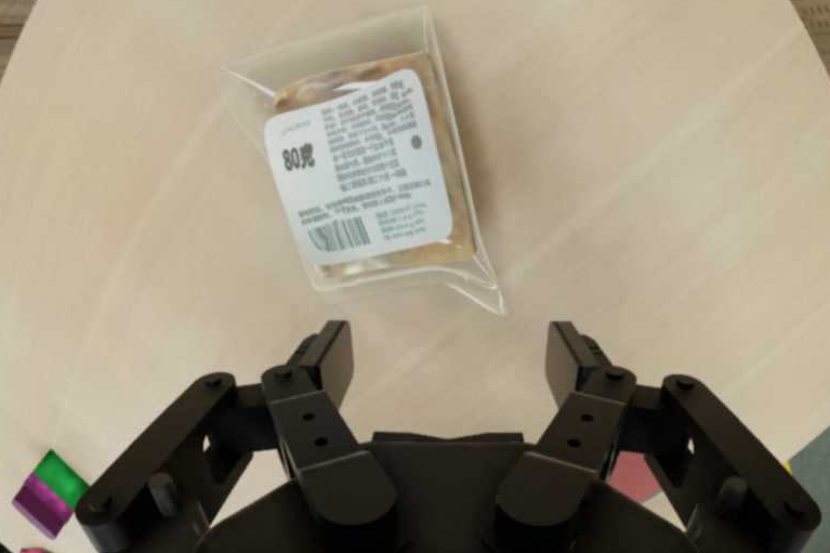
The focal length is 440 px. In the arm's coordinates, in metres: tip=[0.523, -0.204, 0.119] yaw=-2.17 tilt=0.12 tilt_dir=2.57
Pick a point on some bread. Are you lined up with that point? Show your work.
Bread: pixel (380, 124)
Where the gripper would land: (449, 271)
Gap right in the picture ≈ -0.026 m
Gap up in the picture ≈ 0.073 m
Picture right, in the arm's axes = (cos(yaw), sin(yaw)) = (cos(-2.17), sin(-2.17)) = (-0.564, -0.826)
Picture up, in the arm's axes = (-sin(yaw), cos(yaw)) = (0.826, -0.564)
Move = gap right × picture right + gap up × picture up = -0.026 × (-0.564, -0.826) + 0.073 × (0.826, -0.564) = (0.075, -0.020) m
New position = tip + move = (0.523, -0.204) + (0.075, -0.020) = (0.598, -0.224) m
Length of the move = √(0.075² + (-0.020)²) = 0.078 m
Lined up (within 0.02 m)? 0.078 ≥ 0.02, so no
